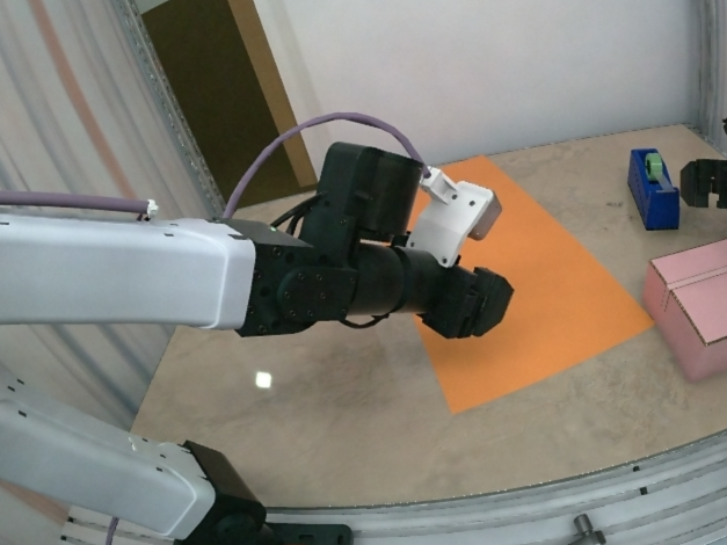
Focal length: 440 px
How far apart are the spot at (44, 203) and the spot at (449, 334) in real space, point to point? Around 315 mm.
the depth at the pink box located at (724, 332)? Around 340 mm.
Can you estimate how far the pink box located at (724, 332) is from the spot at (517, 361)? Around 243 mm.
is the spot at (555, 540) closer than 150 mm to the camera No.
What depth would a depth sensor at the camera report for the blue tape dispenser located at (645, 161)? Around 637 mm.
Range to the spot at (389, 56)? Around 835 mm.
